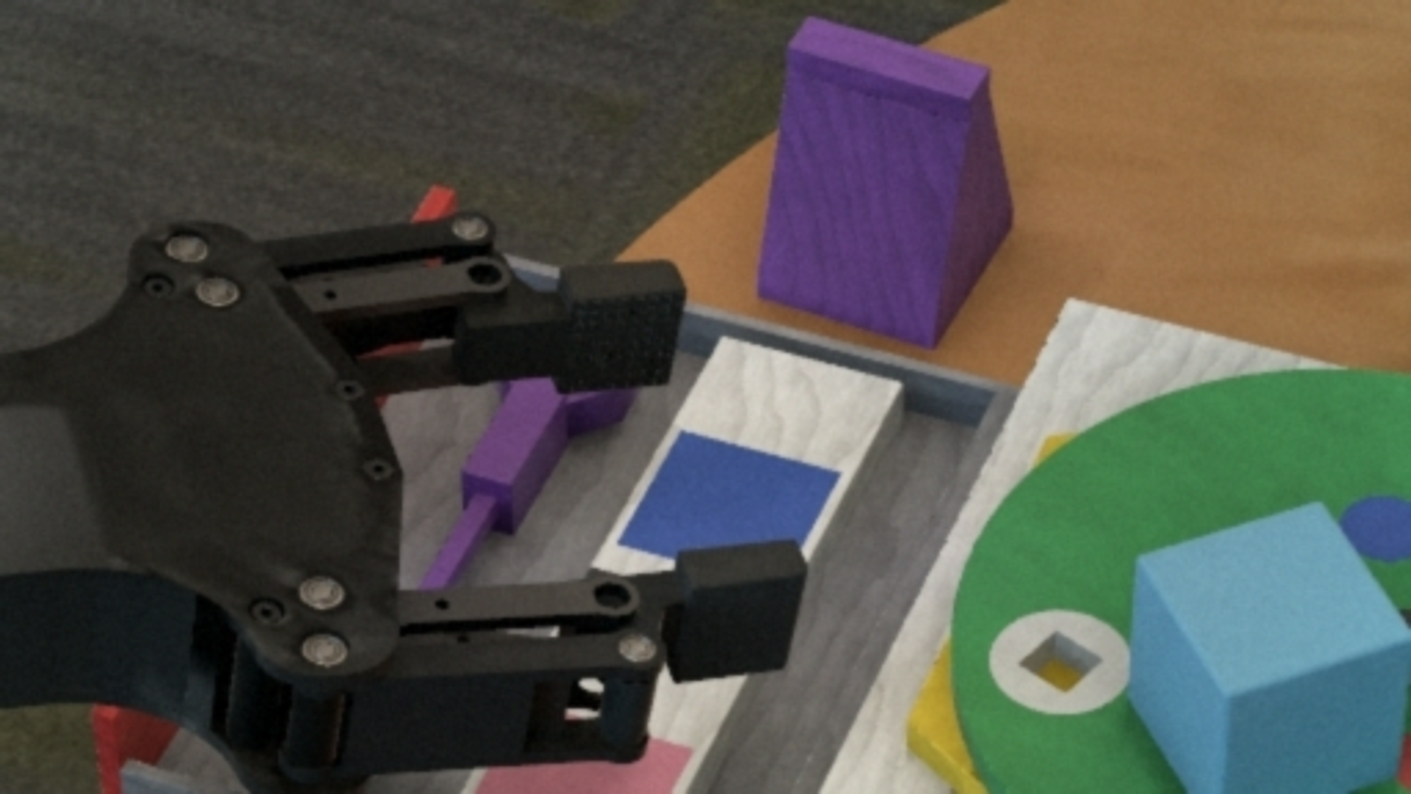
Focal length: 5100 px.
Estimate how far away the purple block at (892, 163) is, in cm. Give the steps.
Real span: about 5.5 cm
Edges: (846, 325), (925, 50)
Span in the image = sqrt((925 - 846)^2 + (325 - 50)^2) = 286 px
Distance from the camera = focal length * real span / span in the image = 5100 * 5.5 / 286 = 98.1 cm
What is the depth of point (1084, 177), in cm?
97.4
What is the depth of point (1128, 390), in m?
0.810
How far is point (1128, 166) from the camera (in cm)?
97.6
